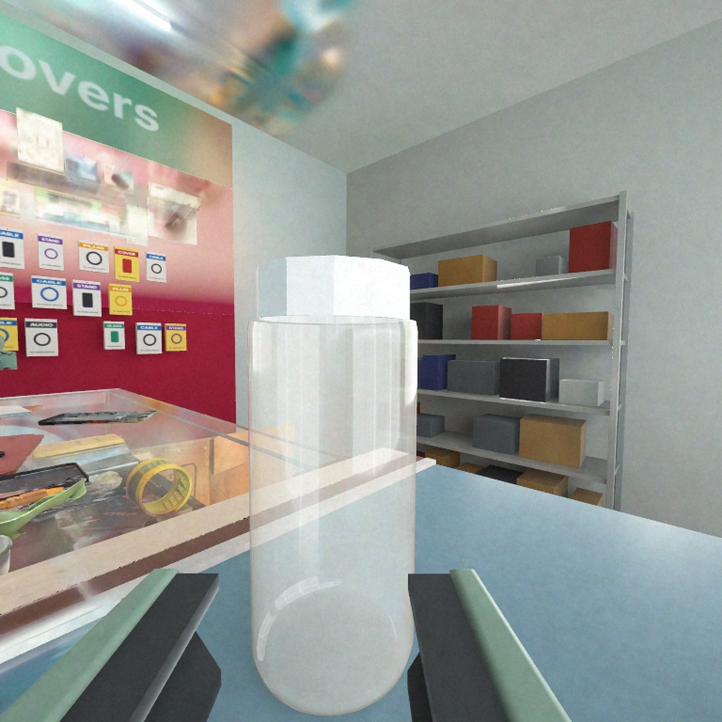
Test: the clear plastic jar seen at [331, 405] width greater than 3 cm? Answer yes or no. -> Yes.
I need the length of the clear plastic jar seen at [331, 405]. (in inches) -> 5.9 in.
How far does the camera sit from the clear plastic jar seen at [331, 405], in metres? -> 0.113 m.
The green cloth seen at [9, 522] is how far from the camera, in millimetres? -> 225 mm.
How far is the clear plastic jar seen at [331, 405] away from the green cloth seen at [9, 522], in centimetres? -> 25.3 cm.
